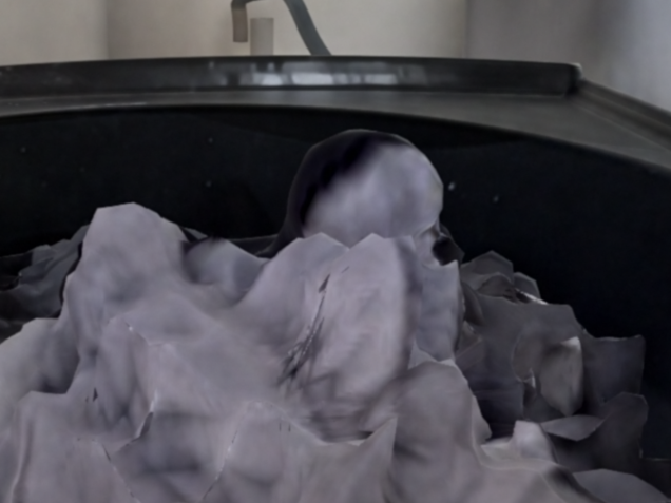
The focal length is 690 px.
Is the point at (121,217) less than 36 cm away from where the picture was taken? Return a boolean.
Answer:
True
Is the point at (56,391) less than 40 cm away from where the picture was taken? Return a boolean.
Answer:
True
Is the point at (19,216) less than 90 cm away from where the picture was taken? Return a boolean.
Answer:
True
Is the point at (43,104) less than 80 cm away from where the picture was taken? Return a boolean.
Answer:
True
Is the point at (591,369) less than 10 cm away from where the picture was taken? Return a boolean.
Answer:
False
Is the point at (399,451) less than 7 cm away from where the picture was taken? Return a boolean.
Answer:
False
Say how far the point at (19,216) is from the point at (56,391).
Answer:
Best guess: 22.3 cm.
